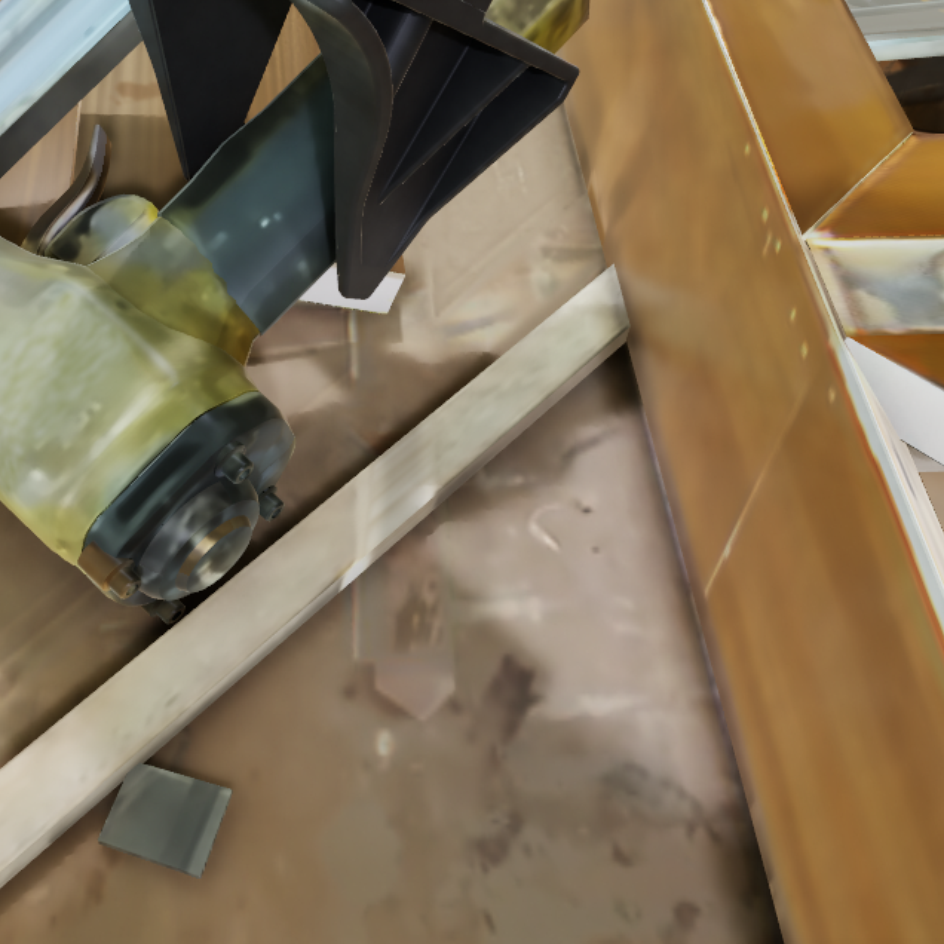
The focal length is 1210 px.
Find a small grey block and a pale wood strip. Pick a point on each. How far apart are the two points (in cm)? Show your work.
Small grey block: pixel (184, 815), depth ≈ 29.7 cm
Pale wood strip: pixel (251, 607), depth ≈ 32.7 cm
Gap across the image ≈ 5.0 cm
Depth gap = 32.7 - 29.7 = 3.0 cm
Distance = √(gap across the image² + depth gap²) = √(5.0² + 3.0²) = 5.8 cm
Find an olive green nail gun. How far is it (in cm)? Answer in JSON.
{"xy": [64, 429], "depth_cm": 30.2}
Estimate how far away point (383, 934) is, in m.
0.284
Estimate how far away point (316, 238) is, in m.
0.325
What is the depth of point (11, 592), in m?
0.337
